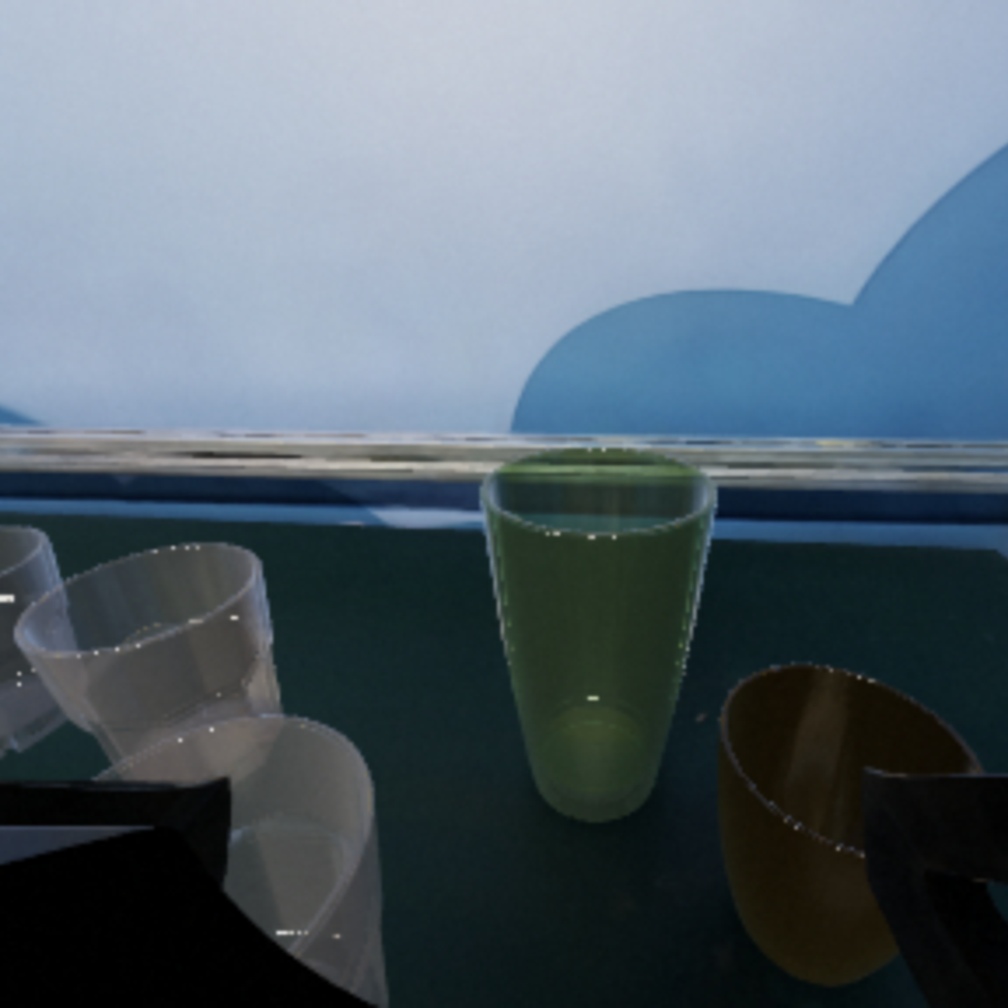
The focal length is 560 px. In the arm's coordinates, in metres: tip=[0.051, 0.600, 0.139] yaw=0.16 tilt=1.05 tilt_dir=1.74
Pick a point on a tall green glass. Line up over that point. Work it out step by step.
Tall green glass: at (586, 600)
Going straight down, the gripper lands: below the image
Error right in the image ≈ 0.010 m
Error up in the image ≈ 0.091 m
Image right, in the arm's axes = (cos(yaw), sin(yaw)) = (cos(0.16), sin(0.16)) = (0.987, 0.159)
Image up, in the arm's axes = (-sin(yaw), cos(yaw)) = (-0.159, 0.987)
Move = error right × image right + error up × image up = 0.010 × (0.987, 0.159) + 0.091 × (-0.159, 0.987) = (-0.005, 0.091) m
New position = tip + move = (0.051, 0.600) + (-0.005, 0.091) = (0.046, 0.691) m
Distance to move = √((-0.005)² + 0.091²) = 0.091 m
Lined up already (within 0.02 m)? 0.091 ≥ 0.02, so no
